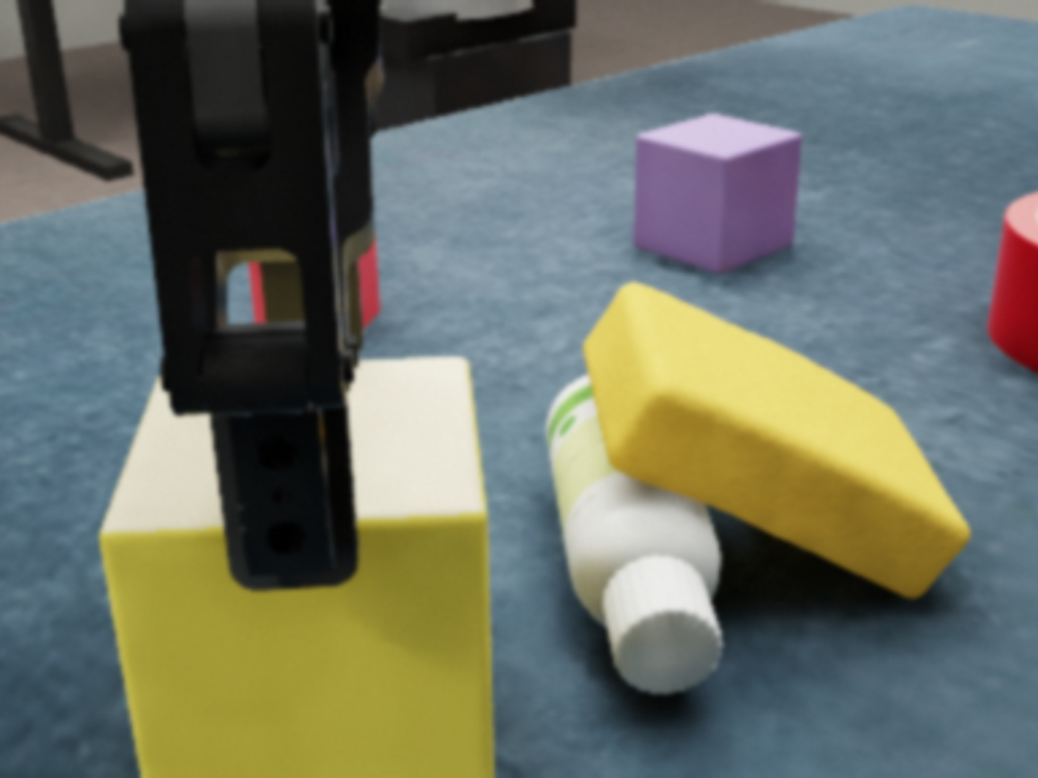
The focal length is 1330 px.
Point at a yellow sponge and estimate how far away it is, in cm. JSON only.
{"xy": [771, 406], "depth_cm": 33.0}
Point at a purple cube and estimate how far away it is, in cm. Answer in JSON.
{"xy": [733, 203], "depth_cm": 54.7}
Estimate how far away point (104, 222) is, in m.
0.630
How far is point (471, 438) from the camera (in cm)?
27.5
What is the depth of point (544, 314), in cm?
52.1
